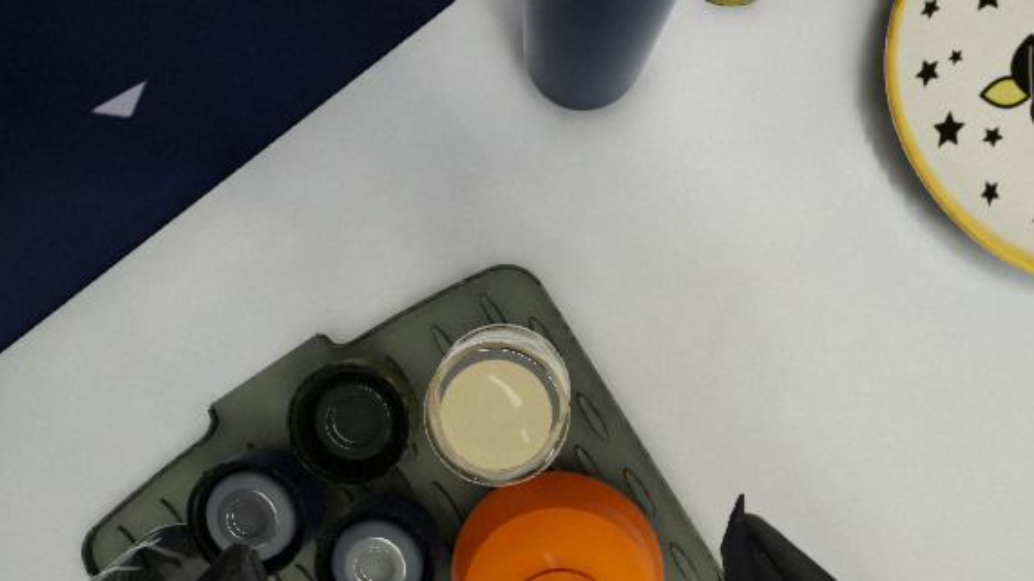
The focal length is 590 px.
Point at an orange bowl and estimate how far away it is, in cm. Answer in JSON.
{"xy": [549, 580], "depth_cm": 28.1}
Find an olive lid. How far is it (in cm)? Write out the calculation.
Pixel: (332, 408)
Edge pixels: (306, 466), (400, 372)
Span in pixels = √((400 - 306)² + (466 - 372)²) = 133 px
Physical span ≈ 6.9 cm
Distance from the camera = focal length × physical span / span in pixels = 590 × 6.9 / 133 = 30.6 cm
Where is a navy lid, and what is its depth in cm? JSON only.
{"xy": [372, 533], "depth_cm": 30.9}
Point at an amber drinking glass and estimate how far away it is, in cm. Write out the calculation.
Pixel: (506, 419)
Edge pixels: (423, 404), (568, 404)
Span in pixels = 568 - 423 = 145 px
Physical span ≈ 6.2 cm
Distance from the camera = focal length × physical span / span in pixels = 590 × 6.2 / 145 = 25.2 cm
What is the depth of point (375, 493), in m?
0.33
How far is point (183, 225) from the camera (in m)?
0.34
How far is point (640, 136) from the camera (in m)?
0.32
